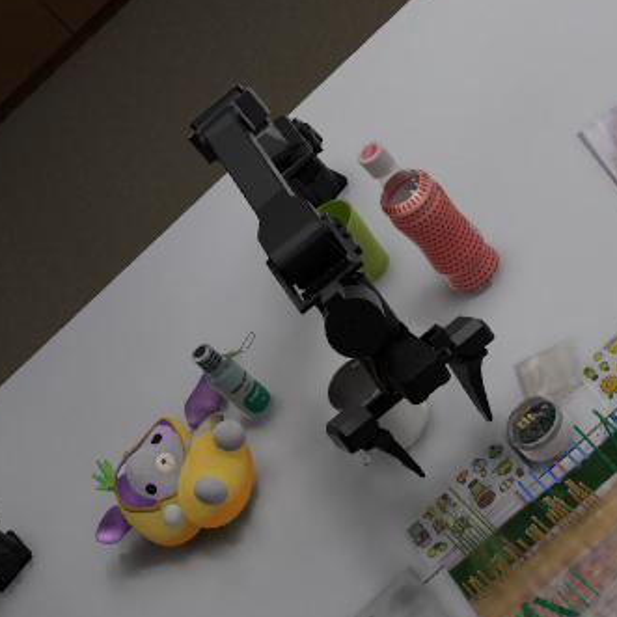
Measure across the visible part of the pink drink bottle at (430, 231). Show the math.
True size: about 6.1 cm
Edges: (416, 245), (457, 208)
Size in pixels = sqrt((457 - 416)^2 + (245 - 208)^2) = 55 px
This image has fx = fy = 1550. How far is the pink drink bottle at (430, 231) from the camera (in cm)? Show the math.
Distance = focal length * true size / size in pixels = 1550 * 6.1 / 55 = 171.9 cm
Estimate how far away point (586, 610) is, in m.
1.45
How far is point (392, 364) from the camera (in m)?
1.48
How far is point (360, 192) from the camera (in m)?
1.98
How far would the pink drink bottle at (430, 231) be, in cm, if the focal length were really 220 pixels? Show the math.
Distance = focal length * true size / size in pixels = 220 * 6.1 / 55 = 24.4 cm
